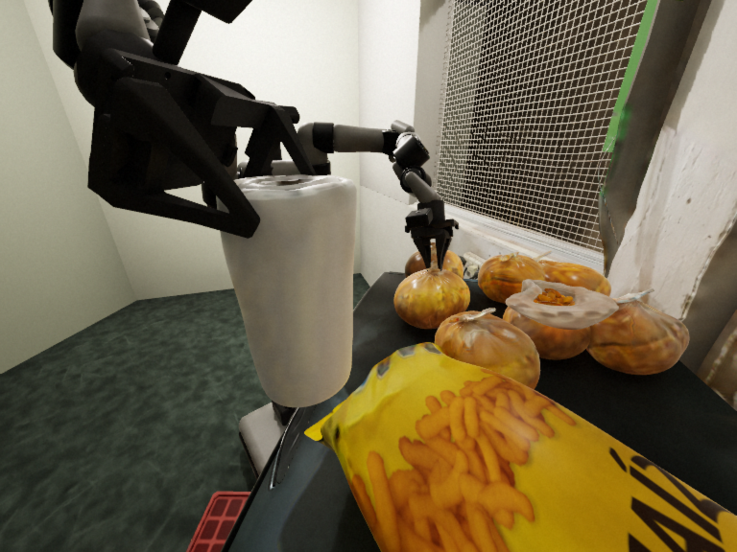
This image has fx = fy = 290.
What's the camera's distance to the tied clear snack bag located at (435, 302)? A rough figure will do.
approximately 55cm
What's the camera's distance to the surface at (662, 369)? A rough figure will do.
approximately 45cm
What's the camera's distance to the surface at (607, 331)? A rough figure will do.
approximately 47cm
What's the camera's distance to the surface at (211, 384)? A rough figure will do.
approximately 183cm
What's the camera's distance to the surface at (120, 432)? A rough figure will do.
approximately 152cm
